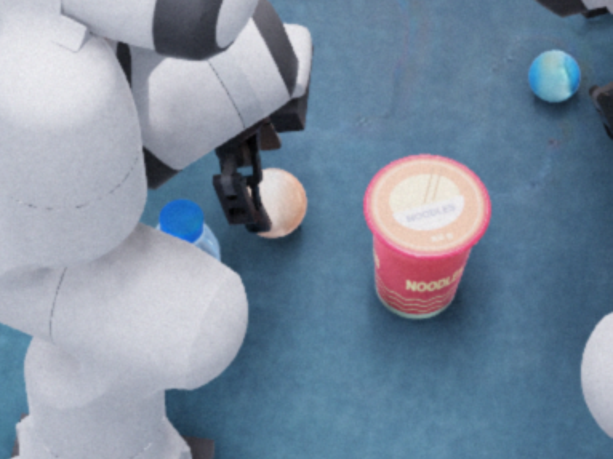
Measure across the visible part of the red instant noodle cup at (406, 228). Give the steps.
Actual span ≈ 10.3 cm
Endpoints: (363, 207), (467, 257)
Span in pixels = sqrt((467 - 363)^2 + (257 - 207)^2) = 115 px
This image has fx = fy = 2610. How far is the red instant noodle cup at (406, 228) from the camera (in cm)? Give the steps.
Depth = focal length * actual span / span in pixels = 2610 * 10.3 / 115 = 233.8 cm
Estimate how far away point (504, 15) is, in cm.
255.3
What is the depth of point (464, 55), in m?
2.526
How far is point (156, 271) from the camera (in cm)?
190.3
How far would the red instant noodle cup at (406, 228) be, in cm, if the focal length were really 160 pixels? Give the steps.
Depth = focal length * actual span / span in pixels = 160 * 10.3 / 115 = 14.3 cm
